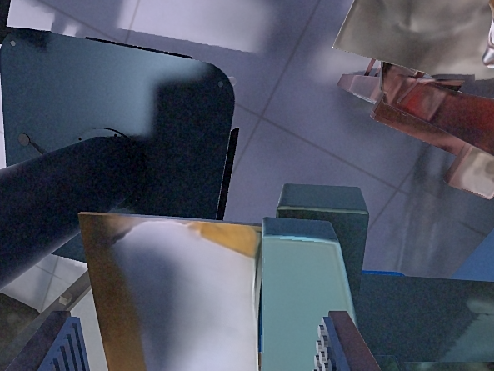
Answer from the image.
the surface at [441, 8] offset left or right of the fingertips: right: 0.215 metres
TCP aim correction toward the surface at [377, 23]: right: 0.160 metres and up: 0.090 metres
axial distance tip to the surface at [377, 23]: 0.360 metres
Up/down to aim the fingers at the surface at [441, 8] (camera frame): up
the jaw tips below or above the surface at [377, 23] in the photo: below
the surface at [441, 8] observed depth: 0.386 metres
